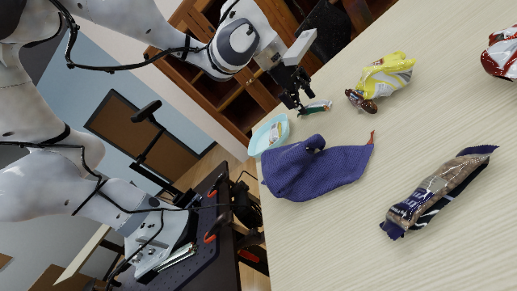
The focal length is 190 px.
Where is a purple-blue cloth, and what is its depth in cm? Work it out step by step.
Position in the image: (280, 166)
Opposite edges: (261, 183), (373, 147)
Size in the image = √((373 - 261)² + (183 - 147)²) = 118 px
Real size ≈ 23.5 cm
Depth = focal length · real size / size in the image = 190 · 23.5 / 118 = 37.8 cm
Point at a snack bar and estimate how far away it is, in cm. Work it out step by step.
Position in the image: (410, 217)
Opposite edges: (386, 234), (493, 144)
Size in the image = √((493 - 386)² + (234 - 144)²) = 140 px
Real size ≈ 16.4 cm
Depth = focal length · real size / size in the image = 190 · 16.4 / 140 = 22.3 cm
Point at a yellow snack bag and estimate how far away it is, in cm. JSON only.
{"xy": [391, 66], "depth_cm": 37.1}
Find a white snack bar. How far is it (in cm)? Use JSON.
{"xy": [310, 108], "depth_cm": 59.3}
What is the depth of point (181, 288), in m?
0.45
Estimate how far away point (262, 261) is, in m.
0.62
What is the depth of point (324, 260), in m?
0.29
